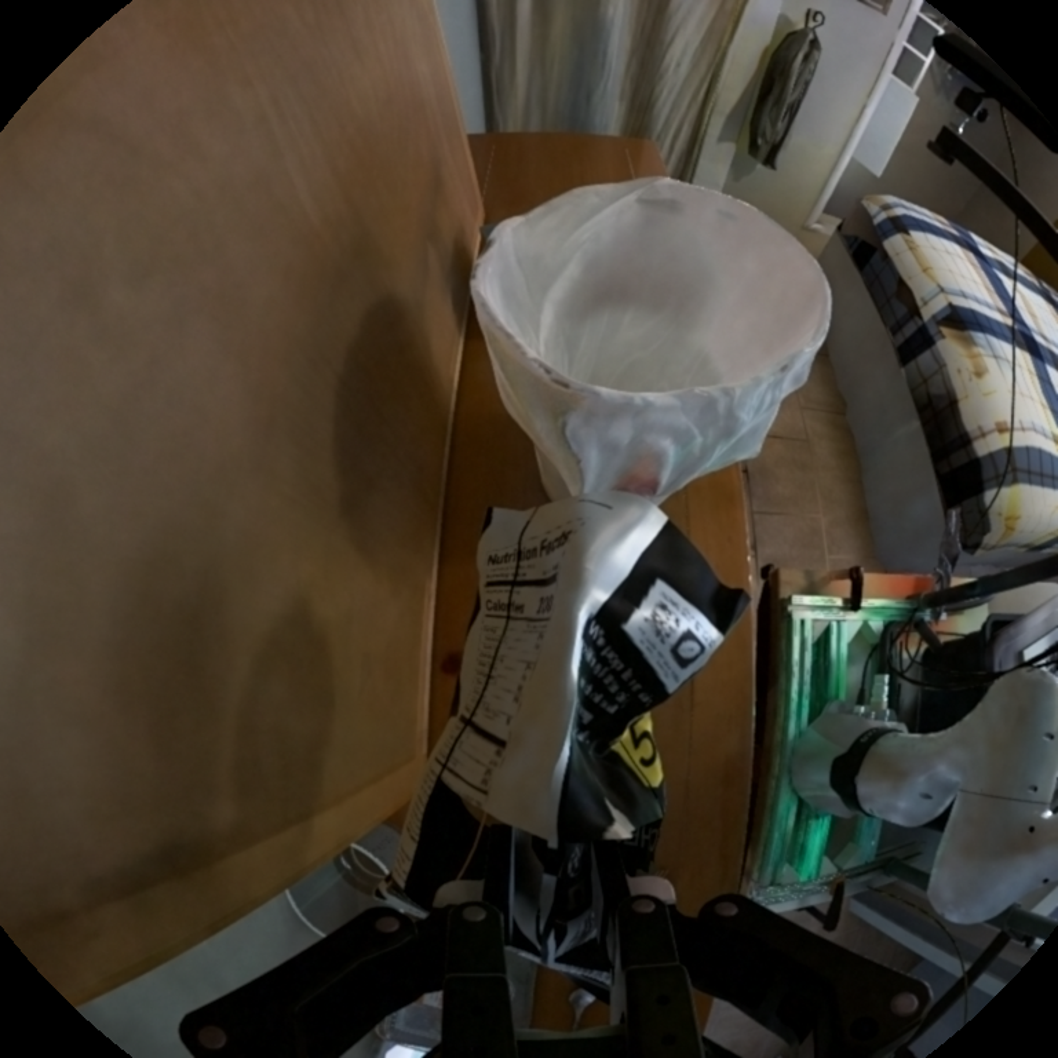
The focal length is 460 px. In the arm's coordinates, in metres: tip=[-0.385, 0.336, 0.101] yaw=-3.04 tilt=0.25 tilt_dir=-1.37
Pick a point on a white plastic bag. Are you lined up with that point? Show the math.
White plastic bag: at (635, 343)
Spot straight below the gripper: (550, 831)
Error right in the picture ≈ 0.093 m
Error up in the picture ≈ 0.354 m
Picture right, in the arm's axes = (cos(yaw), sin(yaw)) = (cos(-3.04), sin(-3.04)) = (-0.995, -0.101)
Picture up, in the arm's axes = (-sin(yaw), cos(yaw)) = (0.101, -0.995)
Move = error right × picture right + error up × picture up = 0.093 × (-0.995, -0.101) + 0.354 × (0.101, -0.995) = (-0.057, -0.362) m
Goal = tip + move = (-0.385, 0.336) + (-0.057, -0.362) = (-0.442, -0.026) m
Distance to move = √((-0.057)² + (-0.362)²) = 0.366 m
Lined up (within 0.02 m)? 0.366 ≥ 0.02, so no
